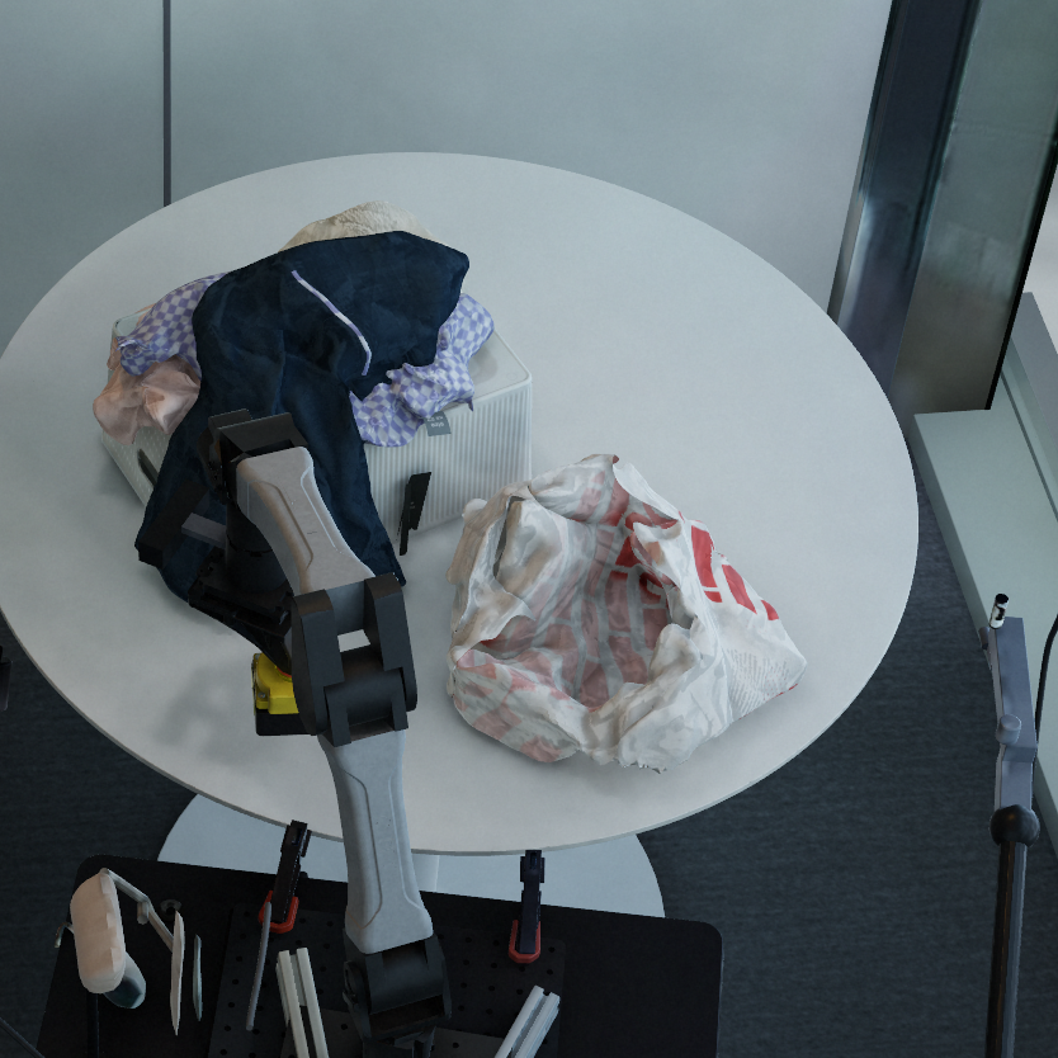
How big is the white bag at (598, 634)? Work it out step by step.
Physical size ≈ 32.4 cm
Endpoints: (499, 489), (685, 761)
Size in the image = sqrt((685 - 499)^2 + (761 - 489)^2) = 330 px
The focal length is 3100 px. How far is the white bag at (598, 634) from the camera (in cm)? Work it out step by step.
Distance = focal length * physical size / size in the image = 3100 * 32.4 / 330 = 304.4 cm
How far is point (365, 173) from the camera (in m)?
3.597
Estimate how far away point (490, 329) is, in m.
3.147
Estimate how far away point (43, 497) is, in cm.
321.3
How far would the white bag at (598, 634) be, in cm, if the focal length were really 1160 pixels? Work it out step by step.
Distance = focal length * physical size / size in the image = 1160 * 32.4 / 330 = 113.9 cm
